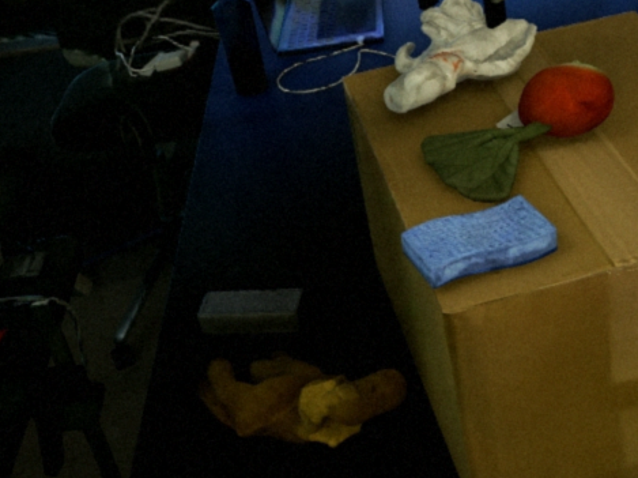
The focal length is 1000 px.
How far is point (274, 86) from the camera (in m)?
1.795
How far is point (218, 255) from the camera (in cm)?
137.2
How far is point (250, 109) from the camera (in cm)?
173.1
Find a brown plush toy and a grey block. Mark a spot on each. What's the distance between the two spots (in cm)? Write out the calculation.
Brown plush toy: pixel (321, 414), depth ≈ 100.3 cm
Grey block: pixel (263, 311), depth ≈ 120.2 cm
Gap in the image plane ≈ 12.6 cm
Depth gap = 120.2 - 100.3 = 19.9 cm
Distance = sqrt(gap in the image plane^2 + depth gap^2) = sqrt(12.6^2 + 19.9^2) = 23.6 cm
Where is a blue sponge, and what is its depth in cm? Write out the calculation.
Location: (525, 230)
Edge pixels: (411, 261), (549, 222)
Apparent size = sqrt((549 - 411)^2 + (261 - 222)^2) = 143 px
Actual size ≈ 11.7 cm
Distance from the camera = focal length * actual size / apparent size = 1000 * 11.7 / 143 = 81.8 cm
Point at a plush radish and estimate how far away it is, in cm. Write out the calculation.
Location: (465, 154)
Edge pixels: (443, 181), (611, 83)
Apparent size = sqrt((611 - 443)^2 + (181 - 83)^2) = 194 px
Actual size ≈ 18.1 cm
Distance from the camera = focal length * actual size / apparent size = 1000 * 18.1 / 194 = 93.3 cm
